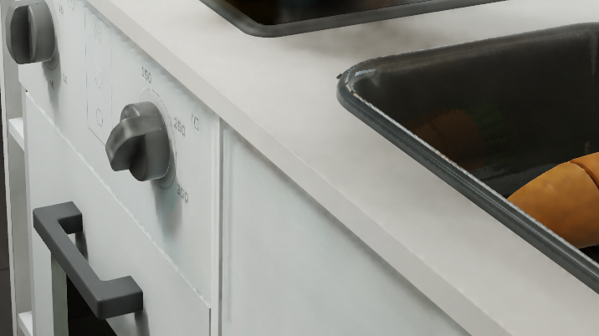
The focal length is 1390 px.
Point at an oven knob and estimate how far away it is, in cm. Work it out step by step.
Location: (146, 135)
Edge pixels: (130, 103), (143, 181)
Size in pixels = sqrt((143 - 130)^2 + (181 - 103)^2) = 79 px
True size: about 4.0 cm
Distance = focal length * true size / size in pixels = 1390 * 4.0 / 79 = 70.4 cm
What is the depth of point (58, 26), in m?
0.847
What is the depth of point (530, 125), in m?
0.649
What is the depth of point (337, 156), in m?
0.541
